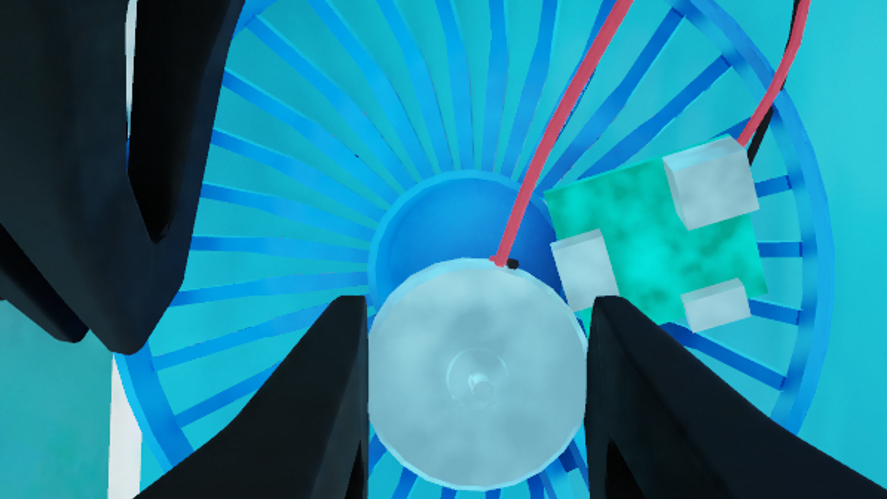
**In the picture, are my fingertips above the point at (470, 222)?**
No.

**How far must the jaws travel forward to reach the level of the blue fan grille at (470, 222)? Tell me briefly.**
It's 4.7 centimeters.

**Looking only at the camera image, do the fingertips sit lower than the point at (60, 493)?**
No.

